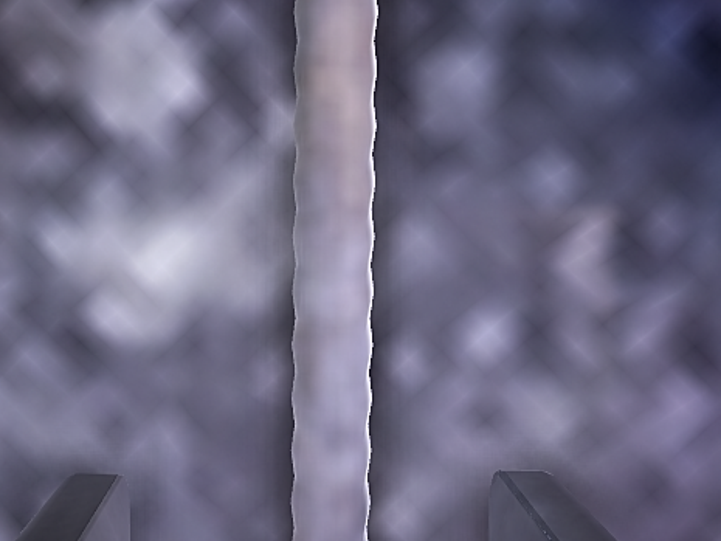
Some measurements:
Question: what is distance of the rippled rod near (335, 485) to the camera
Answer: 9.0 cm

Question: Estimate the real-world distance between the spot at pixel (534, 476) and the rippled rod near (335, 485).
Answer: 2.1 cm

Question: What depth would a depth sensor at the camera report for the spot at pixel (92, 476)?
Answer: 8.1 cm

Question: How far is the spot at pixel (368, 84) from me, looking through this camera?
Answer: 8.9 cm

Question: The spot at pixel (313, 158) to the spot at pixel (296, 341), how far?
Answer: 2.0 cm

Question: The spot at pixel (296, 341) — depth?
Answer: 9.2 cm

